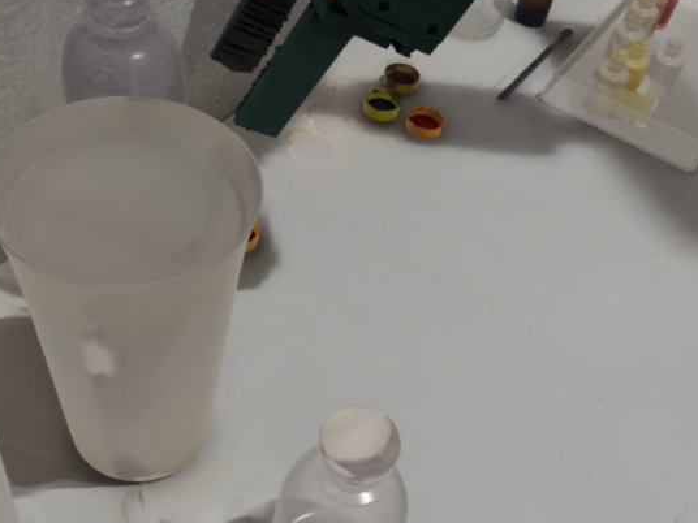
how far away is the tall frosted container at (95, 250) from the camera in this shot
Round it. about 12 inches
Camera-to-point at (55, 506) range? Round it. about 15 inches
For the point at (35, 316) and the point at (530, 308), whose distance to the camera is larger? the point at (530, 308)
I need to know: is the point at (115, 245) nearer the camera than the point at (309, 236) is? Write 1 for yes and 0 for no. 1
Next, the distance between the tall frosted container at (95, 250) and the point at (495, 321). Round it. about 11 inches
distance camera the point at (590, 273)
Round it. about 21 inches
